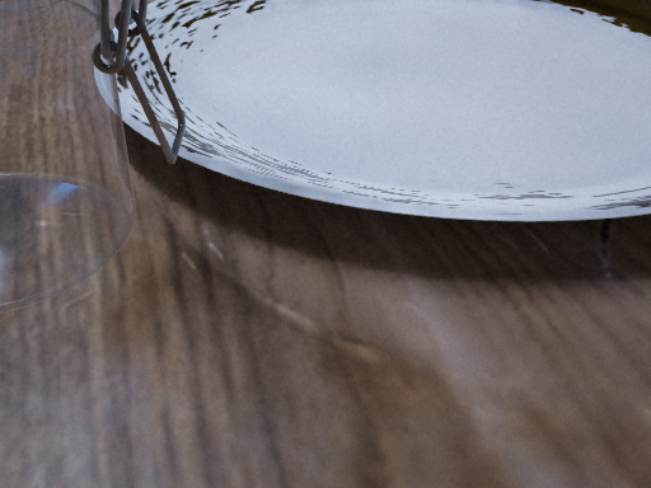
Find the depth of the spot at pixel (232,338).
It's 6.7 inches away.
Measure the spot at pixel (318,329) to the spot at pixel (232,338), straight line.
Straight line: 0.8 inches.
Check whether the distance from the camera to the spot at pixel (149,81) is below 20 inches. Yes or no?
yes
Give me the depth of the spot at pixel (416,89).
11.2 inches from the camera.
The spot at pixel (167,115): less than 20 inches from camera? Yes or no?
yes
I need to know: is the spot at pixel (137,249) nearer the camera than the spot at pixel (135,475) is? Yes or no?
no
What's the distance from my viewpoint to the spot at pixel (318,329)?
Approximately 6.8 inches.
